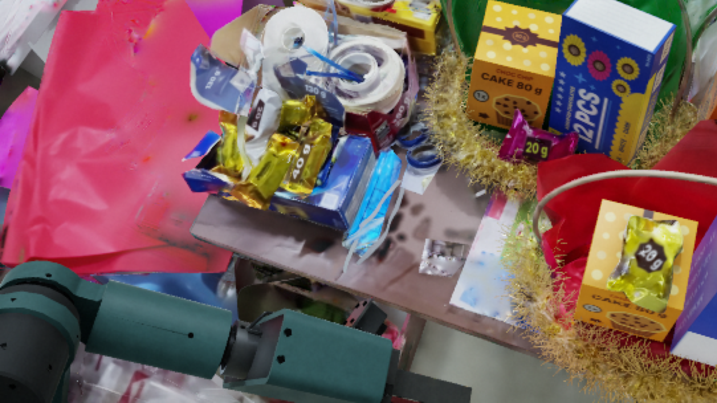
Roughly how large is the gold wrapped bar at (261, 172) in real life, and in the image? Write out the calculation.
True size ≈ 8.4 cm
Edges: (246, 205), (280, 136)
Apparent size = √((280 - 246)² + (205 - 136)²) = 77 px
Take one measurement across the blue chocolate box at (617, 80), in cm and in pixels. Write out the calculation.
True size ≈ 10.4 cm
Edges: (556, 62), (658, 92)
Apparent size = √((658 - 556)² + (92 - 62)²) = 106 px
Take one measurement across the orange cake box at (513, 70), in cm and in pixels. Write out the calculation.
True size ≈ 13.4 cm
Edges: (501, 127), (527, 8)
Apparent size = √((527 - 501)² + (127 - 8)²) = 122 px
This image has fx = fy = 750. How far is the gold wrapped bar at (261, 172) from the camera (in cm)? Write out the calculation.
Distance = focal length · true size / apparent size = 750 · 8.4 / 77 = 81.8 cm
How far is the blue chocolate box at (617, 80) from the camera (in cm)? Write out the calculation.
Distance = focal length · true size / apparent size = 750 · 10.4 / 106 = 73.6 cm
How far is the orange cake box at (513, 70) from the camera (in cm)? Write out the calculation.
Distance = focal length · true size / apparent size = 750 · 13.4 / 122 = 82.4 cm
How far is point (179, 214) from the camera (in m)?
1.161
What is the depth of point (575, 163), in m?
0.713
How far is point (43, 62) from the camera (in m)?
1.763
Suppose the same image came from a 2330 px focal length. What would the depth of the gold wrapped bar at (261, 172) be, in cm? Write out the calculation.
Distance = focal length · true size / apparent size = 2330 · 8.4 / 77 = 254.2 cm
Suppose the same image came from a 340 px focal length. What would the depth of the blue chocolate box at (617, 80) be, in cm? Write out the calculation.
Distance = focal length · true size / apparent size = 340 · 10.4 / 106 = 33.4 cm
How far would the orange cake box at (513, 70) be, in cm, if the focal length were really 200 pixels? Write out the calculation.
Distance = focal length · true size / apparent size = 200 · 13.4 / 122 = 22.0 cm
